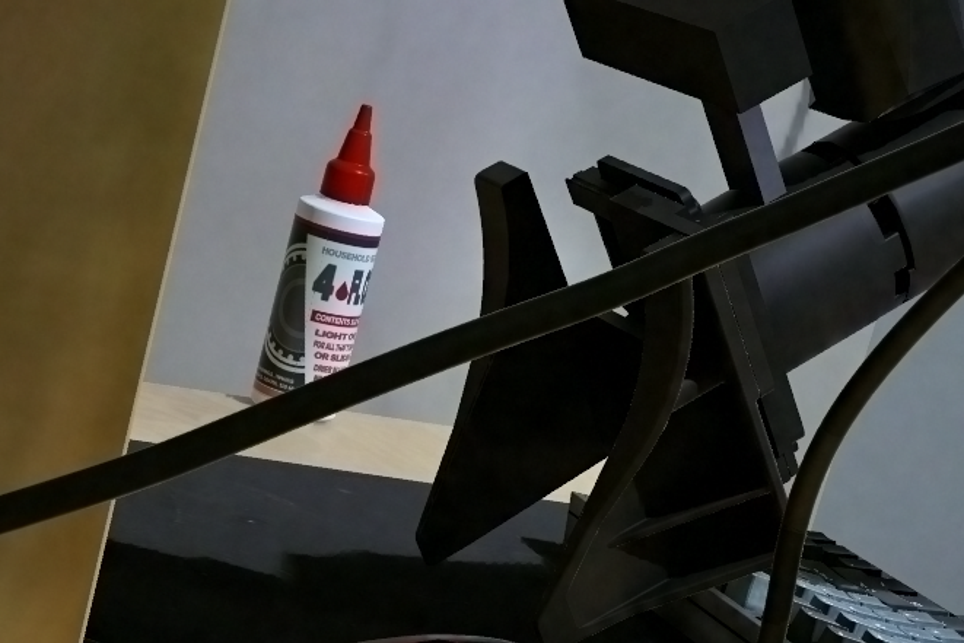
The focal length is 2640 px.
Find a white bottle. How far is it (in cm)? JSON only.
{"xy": [324, 254], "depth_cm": 121.8}
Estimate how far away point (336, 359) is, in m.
1.24
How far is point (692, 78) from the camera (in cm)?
73.9
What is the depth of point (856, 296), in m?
0.79
